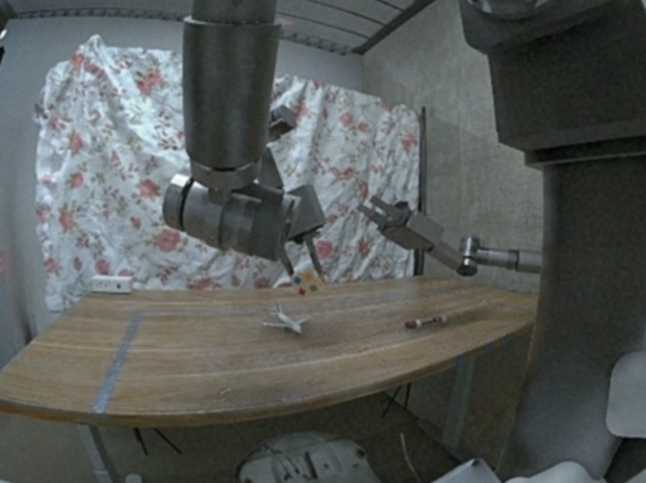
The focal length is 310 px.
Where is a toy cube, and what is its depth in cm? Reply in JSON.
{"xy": [306, 278], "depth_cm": 58.3}
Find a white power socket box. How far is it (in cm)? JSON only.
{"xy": [114, 284], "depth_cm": 79.6}
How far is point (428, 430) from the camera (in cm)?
131.0
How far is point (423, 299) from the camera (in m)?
1.001
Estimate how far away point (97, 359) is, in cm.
39.2
